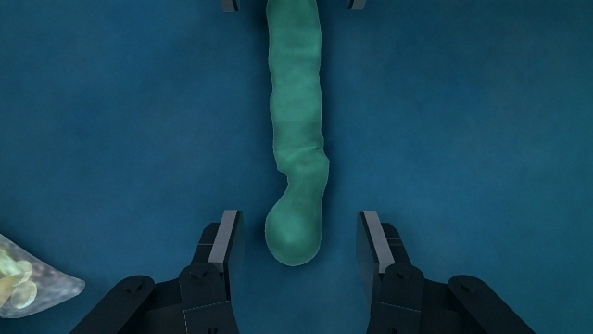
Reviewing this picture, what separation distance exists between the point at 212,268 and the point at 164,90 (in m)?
0.10

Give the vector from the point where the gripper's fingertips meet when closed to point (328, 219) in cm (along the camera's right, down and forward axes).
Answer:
(1.3, -0.4, 2.5)

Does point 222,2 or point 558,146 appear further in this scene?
point 558,146

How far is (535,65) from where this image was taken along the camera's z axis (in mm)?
207

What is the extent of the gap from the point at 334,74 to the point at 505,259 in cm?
11.6

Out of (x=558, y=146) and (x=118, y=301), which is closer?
(x=118, y=301)

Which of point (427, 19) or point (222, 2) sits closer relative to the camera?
point (222, 2)

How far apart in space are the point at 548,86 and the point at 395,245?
116 mm

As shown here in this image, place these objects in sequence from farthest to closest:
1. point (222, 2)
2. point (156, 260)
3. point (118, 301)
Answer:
point (156, 260)
point (222, 2)
point (118, 301)

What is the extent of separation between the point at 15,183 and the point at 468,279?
0.19 meters

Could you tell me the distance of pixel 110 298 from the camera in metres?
0.13

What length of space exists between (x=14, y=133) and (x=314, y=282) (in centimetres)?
15.3

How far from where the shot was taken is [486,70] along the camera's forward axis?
207 millimetres

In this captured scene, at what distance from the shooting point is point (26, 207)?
0.656 feet

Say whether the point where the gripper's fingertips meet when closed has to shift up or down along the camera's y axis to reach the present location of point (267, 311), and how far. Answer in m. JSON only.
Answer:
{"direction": "down", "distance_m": 0.038}

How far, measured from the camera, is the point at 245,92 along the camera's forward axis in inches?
8.05

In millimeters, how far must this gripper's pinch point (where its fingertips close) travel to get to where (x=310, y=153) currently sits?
35

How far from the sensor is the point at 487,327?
0.12 metres

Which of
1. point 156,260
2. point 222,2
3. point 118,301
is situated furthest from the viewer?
point 156,260

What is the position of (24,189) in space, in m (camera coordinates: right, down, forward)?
(-0.124, 0.010, 0.200)

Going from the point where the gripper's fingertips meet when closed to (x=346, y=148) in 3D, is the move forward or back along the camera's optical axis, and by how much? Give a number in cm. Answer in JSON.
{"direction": "forward", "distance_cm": 2.7}

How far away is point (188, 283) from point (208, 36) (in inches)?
4.76

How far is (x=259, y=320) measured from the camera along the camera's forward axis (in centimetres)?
19.9

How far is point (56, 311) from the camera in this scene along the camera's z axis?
0.20 m

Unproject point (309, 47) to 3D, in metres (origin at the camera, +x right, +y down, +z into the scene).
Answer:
(0.006, -0.052, 0.192)

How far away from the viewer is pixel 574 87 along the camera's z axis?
0.680 ft

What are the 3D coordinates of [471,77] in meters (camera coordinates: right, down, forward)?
(0.082, -0.042, 0.207)
